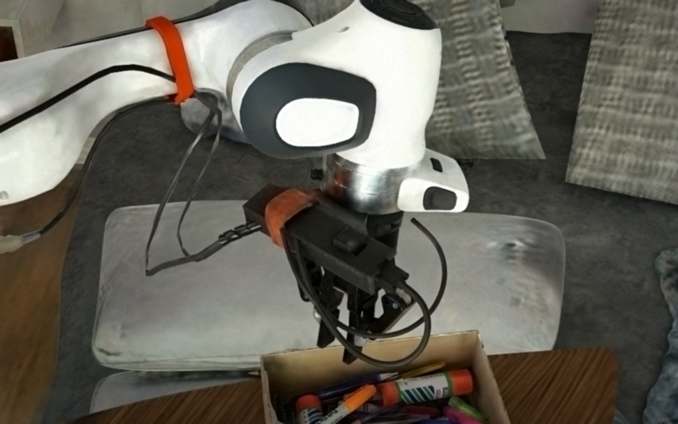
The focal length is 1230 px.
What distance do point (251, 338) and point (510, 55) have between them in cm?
78.6

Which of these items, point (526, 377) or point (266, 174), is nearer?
point (526, 377)

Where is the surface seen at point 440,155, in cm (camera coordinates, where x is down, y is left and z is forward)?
(-5.2, -9.3, 112.5)

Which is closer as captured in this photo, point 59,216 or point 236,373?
point 59,216

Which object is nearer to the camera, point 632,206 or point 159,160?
point 632,206

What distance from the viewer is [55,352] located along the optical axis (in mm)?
2722

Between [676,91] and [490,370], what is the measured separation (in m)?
1.198

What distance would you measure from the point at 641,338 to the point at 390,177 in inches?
46.08

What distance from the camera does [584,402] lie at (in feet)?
4.488

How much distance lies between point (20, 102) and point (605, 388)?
2.493 feet

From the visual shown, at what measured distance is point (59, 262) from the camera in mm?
2940

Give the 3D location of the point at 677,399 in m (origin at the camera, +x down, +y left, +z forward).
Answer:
(0.298, -0.538, 1.957)

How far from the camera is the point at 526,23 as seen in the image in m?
2.791

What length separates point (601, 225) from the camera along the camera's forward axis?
90.72 inches

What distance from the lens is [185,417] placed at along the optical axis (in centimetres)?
135.6

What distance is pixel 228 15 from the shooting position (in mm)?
1059

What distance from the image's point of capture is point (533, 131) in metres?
2.243
